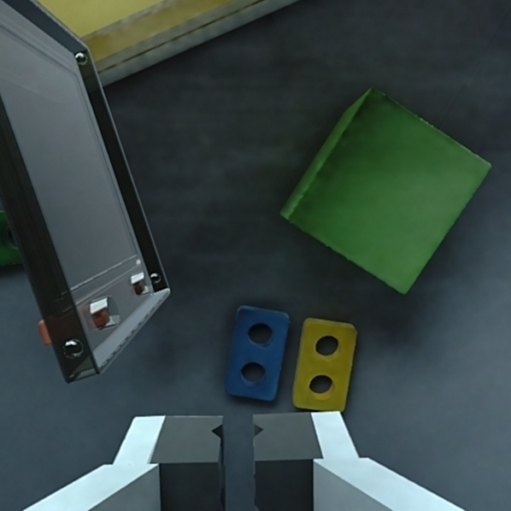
Q1. How far back from the lens is the yellow block at (300, 396)?
A1. Approx. 25.9 centimeters.

Q2. Need the vertical delta between the gripper's pointing axis and the green cube in gripper coordinates.
A2. Up: 4.2 centimeters.

Q3. For the next grasp on the green cube, shift left or shift right?
A3. Right.

Q4. How much up-down offset separates the spot at (346, 211) from the TCP's approach line in the tool frame?
A4. Up: 3.4 centimeters.

